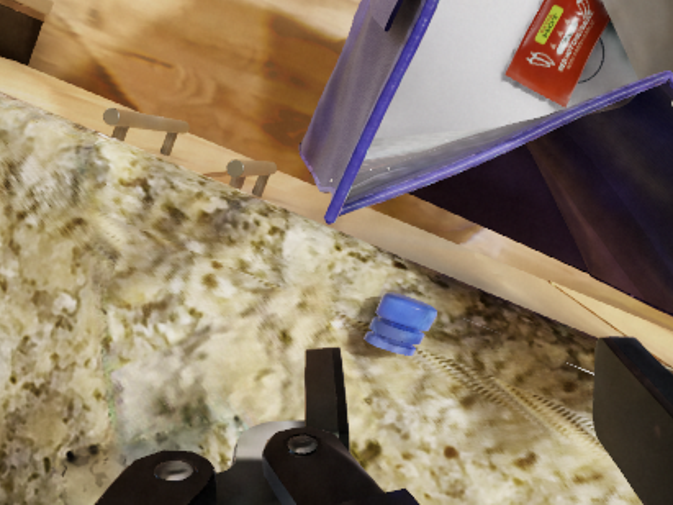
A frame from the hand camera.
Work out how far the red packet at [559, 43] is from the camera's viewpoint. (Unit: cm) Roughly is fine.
52 centimetres or so.
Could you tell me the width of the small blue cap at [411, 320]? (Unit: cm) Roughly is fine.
The small blue cap at [411, 320]: about 2 centimetres.
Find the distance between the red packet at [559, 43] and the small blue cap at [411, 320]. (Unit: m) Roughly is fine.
0.27 metres
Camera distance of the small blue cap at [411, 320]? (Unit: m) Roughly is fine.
I'd estimate 0.33 metres.
